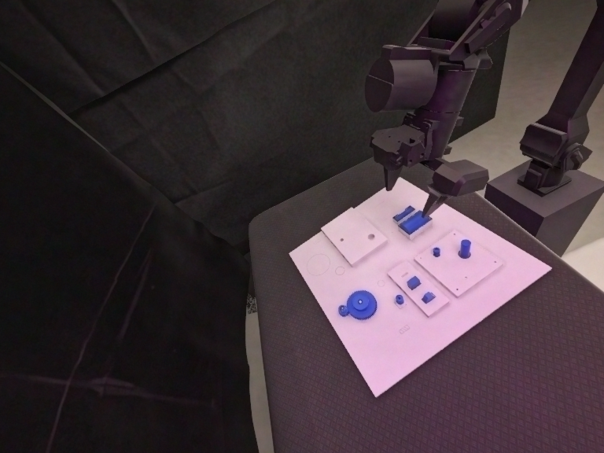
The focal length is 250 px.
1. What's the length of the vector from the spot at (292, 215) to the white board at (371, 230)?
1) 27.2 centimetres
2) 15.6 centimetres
1
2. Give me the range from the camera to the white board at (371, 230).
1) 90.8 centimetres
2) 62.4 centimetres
2
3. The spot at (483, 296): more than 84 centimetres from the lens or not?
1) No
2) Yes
1
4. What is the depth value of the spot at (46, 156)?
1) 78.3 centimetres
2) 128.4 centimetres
1
